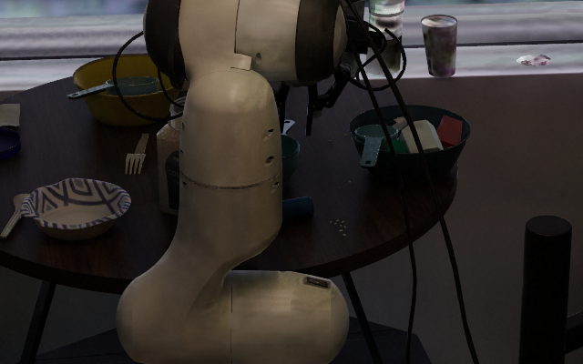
(1) What's the biggest dimension of the cup near (435, 32) (cm)? A rough figure will do. Say it as you would aloud.
Solution: twelve centimetres
(2) Would you mind estimating how wide the cup near (435, 32) is (cm)? A rough figure will do. Say it as you would aloud.
Solution: six centimetres
(3) Is the cup near (435, 32) nearer the camera than the blue cylinder near (292, 214), or is it the reverse?
Solution: the blue cylinder
